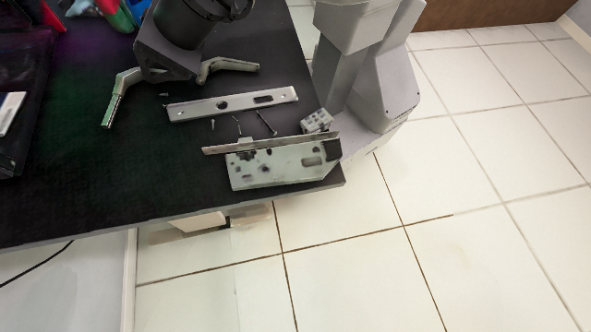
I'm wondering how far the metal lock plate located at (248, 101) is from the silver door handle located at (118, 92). That's roughly 17.7 centimetres.
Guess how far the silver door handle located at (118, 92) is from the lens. Approximately 32.7 centimetres.
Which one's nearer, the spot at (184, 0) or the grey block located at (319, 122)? It looks like the spot at (184, 0) is nearer.
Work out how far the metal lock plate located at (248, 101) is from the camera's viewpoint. It's about 35.0 centimetres away.
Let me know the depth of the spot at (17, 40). About 35.0 centimetres from the camera.
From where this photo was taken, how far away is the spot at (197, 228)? Maybe 93.3 centimetres.
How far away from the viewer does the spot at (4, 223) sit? 25.6 centimetres.
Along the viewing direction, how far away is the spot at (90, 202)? Its depth is about 27.4 centimetres.
